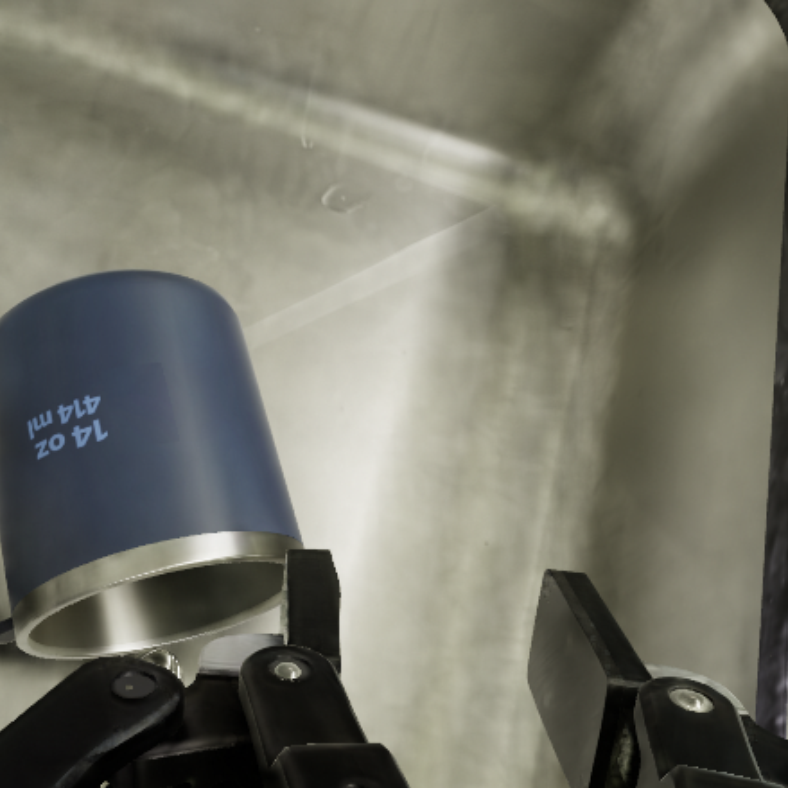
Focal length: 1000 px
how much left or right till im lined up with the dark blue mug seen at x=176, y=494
left by 0.055m
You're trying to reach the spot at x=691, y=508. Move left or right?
right
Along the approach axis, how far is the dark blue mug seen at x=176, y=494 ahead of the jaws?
0.099m
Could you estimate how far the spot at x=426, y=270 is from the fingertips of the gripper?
0.271m
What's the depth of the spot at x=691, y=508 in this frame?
0.291m
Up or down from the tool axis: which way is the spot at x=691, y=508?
down
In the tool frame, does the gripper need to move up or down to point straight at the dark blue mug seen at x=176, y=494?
down
